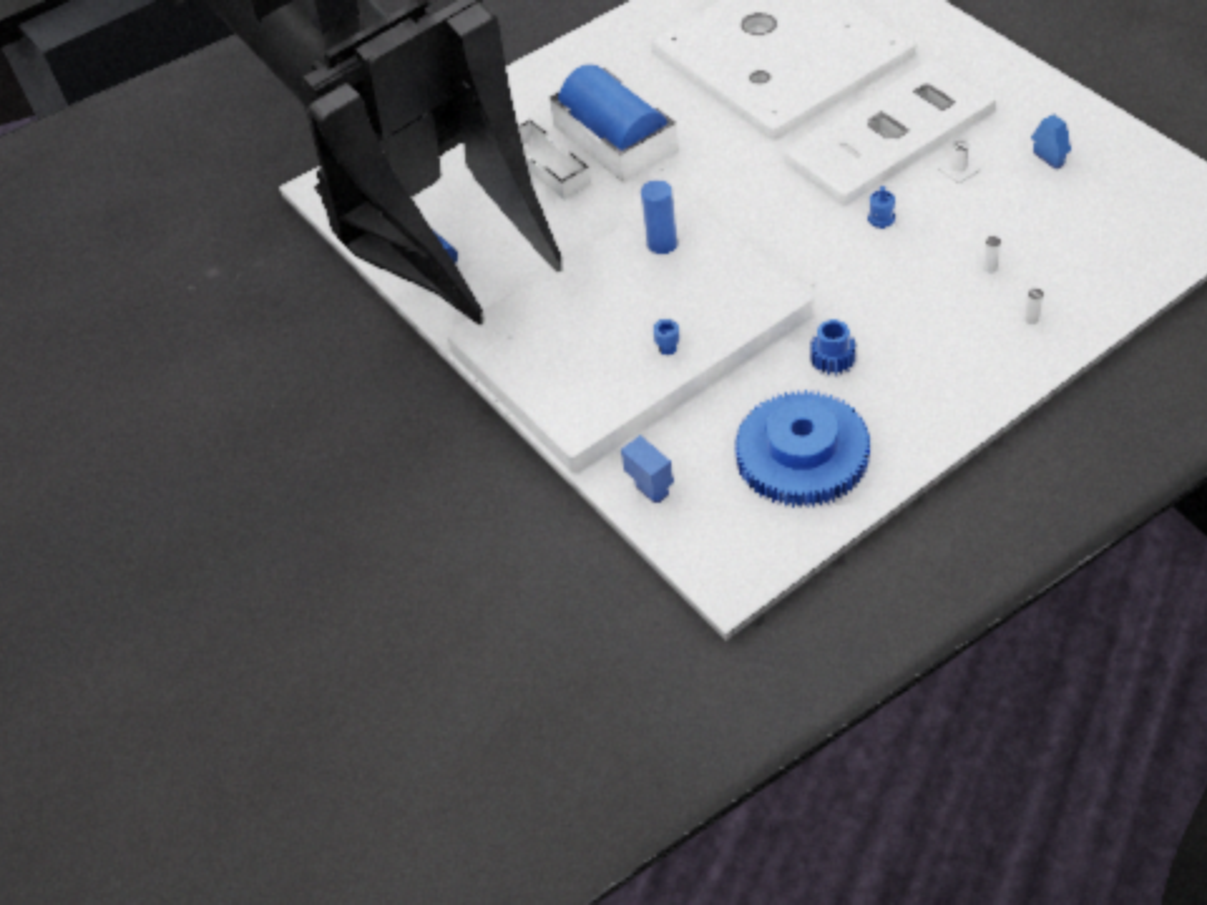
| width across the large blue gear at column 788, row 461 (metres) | 0.062 |
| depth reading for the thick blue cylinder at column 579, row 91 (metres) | 0.843 |
